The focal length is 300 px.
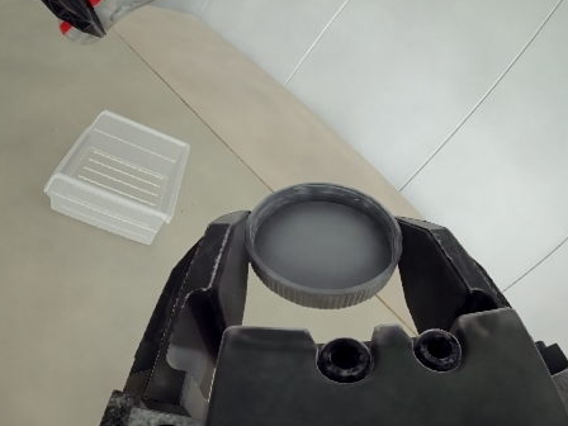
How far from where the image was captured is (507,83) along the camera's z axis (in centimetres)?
49.4

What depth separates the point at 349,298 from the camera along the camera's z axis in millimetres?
77

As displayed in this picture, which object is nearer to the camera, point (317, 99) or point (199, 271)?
point (199, 271)

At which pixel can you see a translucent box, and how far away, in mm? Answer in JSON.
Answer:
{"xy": [122, 162], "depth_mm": 261}

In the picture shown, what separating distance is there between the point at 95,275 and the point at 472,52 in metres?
0.758

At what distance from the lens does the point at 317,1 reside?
637 millimetres

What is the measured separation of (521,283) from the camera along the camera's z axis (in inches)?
23.76

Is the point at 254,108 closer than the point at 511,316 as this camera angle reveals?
No

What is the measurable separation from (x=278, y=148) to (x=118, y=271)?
328 millimetres

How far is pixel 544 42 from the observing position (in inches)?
16.19

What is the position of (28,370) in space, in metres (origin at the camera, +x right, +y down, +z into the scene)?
(-0.149, 0.092, 0.113)

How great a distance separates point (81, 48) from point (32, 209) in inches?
12.76

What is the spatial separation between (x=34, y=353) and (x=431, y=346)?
202 millimetres

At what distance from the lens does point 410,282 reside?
0.281 feet

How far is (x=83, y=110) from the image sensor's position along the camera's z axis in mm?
272

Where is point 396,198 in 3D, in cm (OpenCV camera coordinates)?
(25.1, -3.2, 64.1)

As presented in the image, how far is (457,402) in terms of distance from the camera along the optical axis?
2.1 centimetres

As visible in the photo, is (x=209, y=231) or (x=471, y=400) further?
(x=209, y=231)
